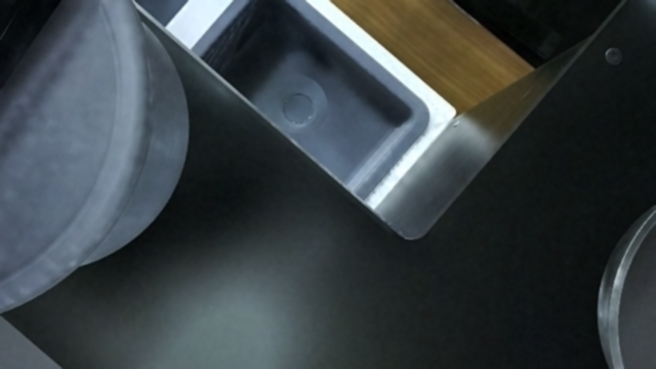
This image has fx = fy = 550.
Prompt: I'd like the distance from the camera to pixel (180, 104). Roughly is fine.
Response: 22 centimetres

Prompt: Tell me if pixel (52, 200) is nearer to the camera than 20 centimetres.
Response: yes

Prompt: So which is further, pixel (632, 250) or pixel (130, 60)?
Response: pixel (632, 250)

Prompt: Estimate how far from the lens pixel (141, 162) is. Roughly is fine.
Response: 16 centimetres

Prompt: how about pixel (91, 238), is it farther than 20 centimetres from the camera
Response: no

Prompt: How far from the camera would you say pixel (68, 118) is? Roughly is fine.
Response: 15 centimetres

